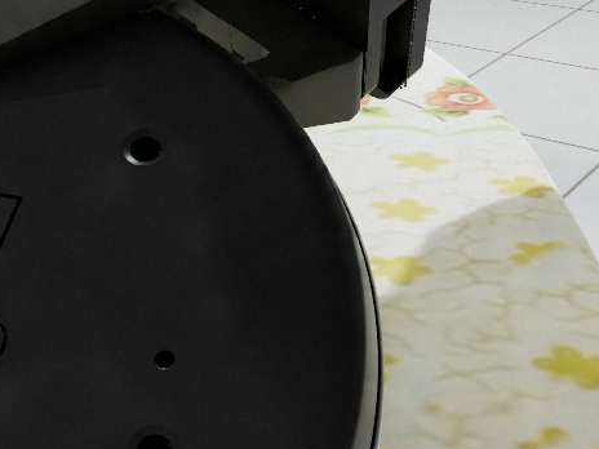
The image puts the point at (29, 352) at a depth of 144 mm.
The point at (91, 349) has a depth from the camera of 144 mm.
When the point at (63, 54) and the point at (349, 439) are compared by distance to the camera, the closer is the point at (349, 439).
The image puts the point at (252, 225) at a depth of 155 mm.
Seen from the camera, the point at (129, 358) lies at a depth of 143 mm.
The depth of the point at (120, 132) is 166 mm.
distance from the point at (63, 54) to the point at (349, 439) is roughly 85 mm
